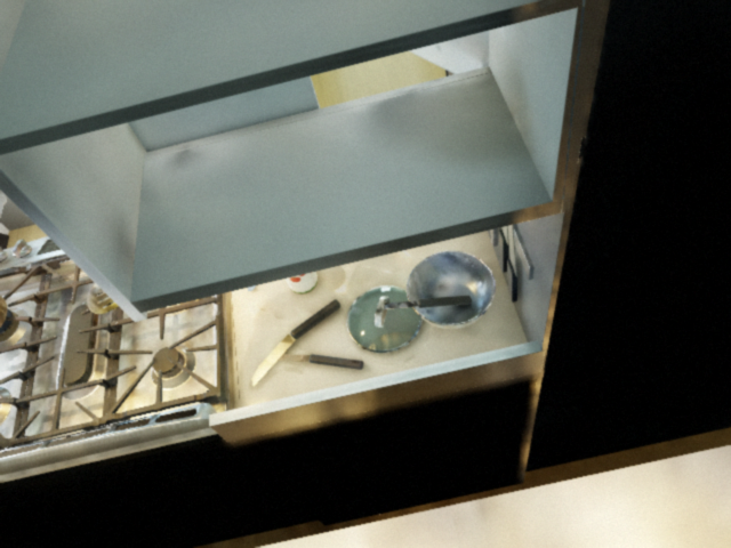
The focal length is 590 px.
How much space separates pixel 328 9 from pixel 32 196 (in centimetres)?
37.6

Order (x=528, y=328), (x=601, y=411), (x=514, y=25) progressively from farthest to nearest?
(x=601, y=411) → (x=528, y=328) → (x=514, y=25)

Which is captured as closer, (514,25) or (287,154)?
(514,25)

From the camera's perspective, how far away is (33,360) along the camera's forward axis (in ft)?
4.772

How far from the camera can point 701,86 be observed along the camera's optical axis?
2.259ft

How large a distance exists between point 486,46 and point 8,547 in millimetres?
1751

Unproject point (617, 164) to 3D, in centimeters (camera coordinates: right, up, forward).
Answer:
(33.1, 14.4, 77.8)

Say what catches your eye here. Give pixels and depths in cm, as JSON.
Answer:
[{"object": "utensil", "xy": [439, 303], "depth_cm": 130.5}, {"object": "black handled knife", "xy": [322, 359], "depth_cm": 132.1}]

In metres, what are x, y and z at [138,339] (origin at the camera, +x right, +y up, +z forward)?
(-0.572, -0.166, 1.493)

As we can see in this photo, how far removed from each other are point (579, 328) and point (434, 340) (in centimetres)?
31.1

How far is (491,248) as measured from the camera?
4.674 feet

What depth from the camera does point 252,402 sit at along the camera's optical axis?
1307 millimetres

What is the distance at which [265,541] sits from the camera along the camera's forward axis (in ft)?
6.584

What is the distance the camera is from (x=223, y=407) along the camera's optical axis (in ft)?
4.281

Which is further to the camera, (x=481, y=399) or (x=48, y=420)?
(x=48, y=420)

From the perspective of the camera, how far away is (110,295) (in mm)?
797

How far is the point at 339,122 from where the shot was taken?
0.943m

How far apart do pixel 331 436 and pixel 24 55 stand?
0.970 metres
